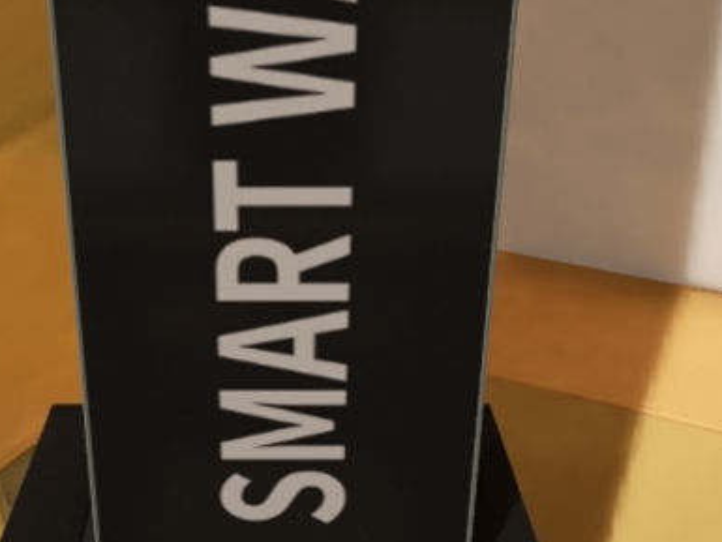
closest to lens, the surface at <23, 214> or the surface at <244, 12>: surface at <244, 12>
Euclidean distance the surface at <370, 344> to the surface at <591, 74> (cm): 12.7
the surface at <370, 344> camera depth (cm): 8.0
